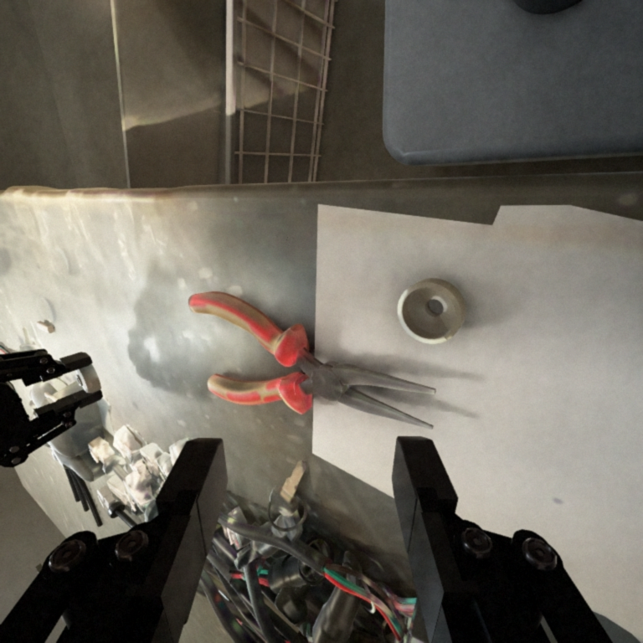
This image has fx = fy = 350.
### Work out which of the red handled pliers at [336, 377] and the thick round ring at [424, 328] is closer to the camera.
The thick round ring.

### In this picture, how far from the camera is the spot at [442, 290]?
125 millimetres.

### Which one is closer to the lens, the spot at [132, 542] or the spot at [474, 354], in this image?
The spot at [132, 542].

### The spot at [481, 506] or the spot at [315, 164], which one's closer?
The spot at [481, 506].

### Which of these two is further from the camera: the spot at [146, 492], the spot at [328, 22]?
The spot at [328, 22].

